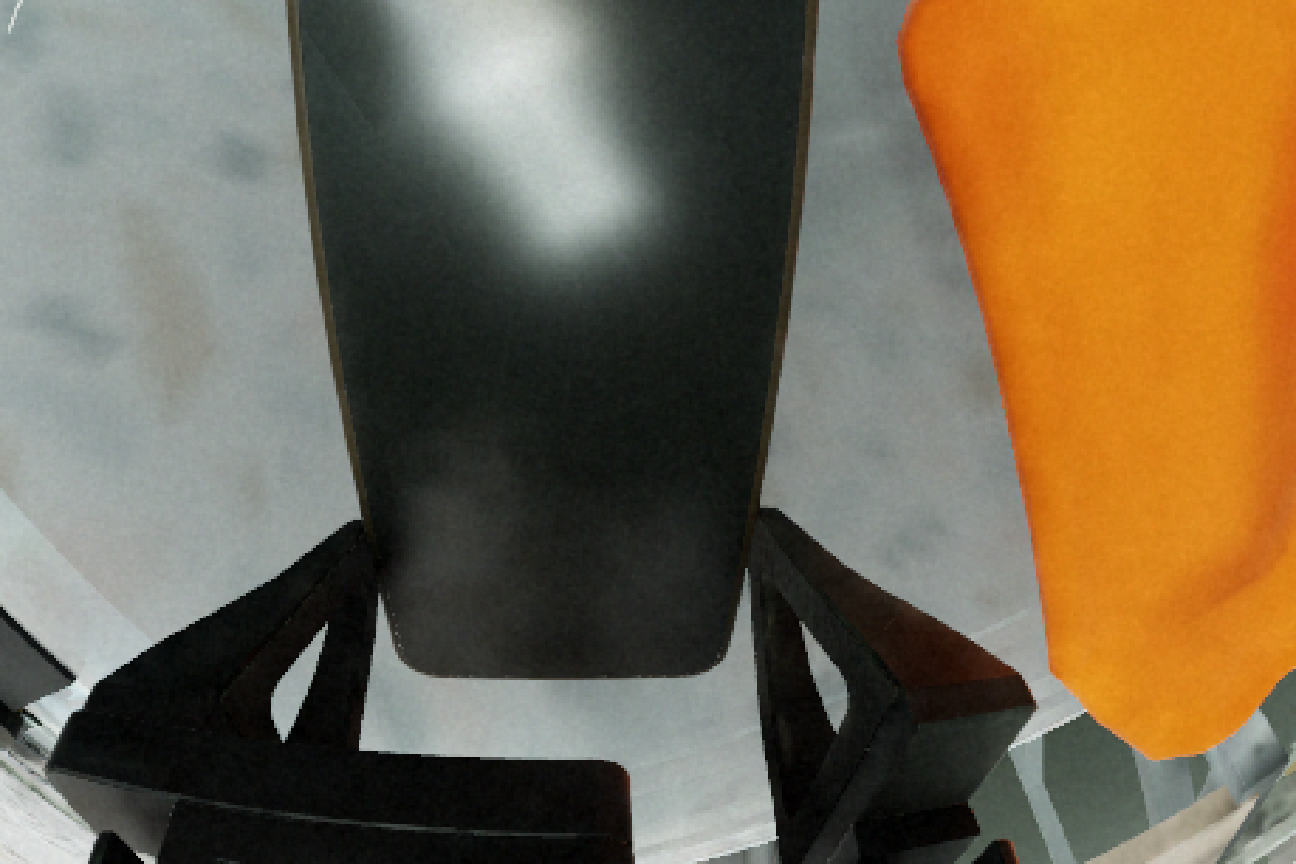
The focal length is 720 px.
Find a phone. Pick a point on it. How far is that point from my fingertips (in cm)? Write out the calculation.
Where the fingertips would meet: pixel (559, 542), depth: about 14.8 cm
Phone: pixel (602, 168), depth: about 9.9 cm
Forward = object depth - fingertip depth = 9.9 - 14.8 = -4.9 cm
Right of the fingertips: about 0.7 cm
Down from the fingertips: about -6.1 cm
Total distance = sqrt(forward^2 + right^2 + down^2) = sqrt((-4.9)^2 + 0.7^2 + (-6.1)^2) = 7.9 cm
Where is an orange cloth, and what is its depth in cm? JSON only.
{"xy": [1277, 419], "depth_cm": 13.3}
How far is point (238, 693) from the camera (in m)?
0.08
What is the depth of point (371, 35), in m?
0.09
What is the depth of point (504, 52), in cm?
9.0
